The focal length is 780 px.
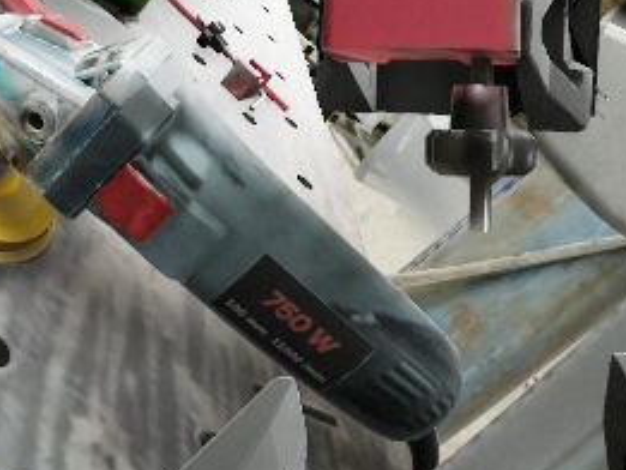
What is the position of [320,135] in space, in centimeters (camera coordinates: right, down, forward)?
(0.6, -9.1, 71.2)

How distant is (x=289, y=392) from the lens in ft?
0.36

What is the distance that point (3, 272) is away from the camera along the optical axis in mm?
302

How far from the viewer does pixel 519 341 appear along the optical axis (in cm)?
87.9

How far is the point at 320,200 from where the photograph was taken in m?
0.60

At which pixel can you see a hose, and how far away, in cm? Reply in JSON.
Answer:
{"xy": [526, 257], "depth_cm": 84.1}

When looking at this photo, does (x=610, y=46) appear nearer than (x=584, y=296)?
Yes

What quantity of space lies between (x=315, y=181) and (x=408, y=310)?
301 mm

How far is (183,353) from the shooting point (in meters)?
0.35

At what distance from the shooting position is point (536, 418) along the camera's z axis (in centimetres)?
21.2

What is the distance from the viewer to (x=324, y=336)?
1.009 feet

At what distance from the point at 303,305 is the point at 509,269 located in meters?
0.61

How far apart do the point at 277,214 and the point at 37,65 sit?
4.17 inches

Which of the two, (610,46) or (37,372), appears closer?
(37,372)

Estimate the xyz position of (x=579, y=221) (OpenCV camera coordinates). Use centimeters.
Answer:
(29.3, -1.2, 82.9)

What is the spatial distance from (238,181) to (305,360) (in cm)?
7.7

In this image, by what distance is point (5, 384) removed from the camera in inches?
10.33
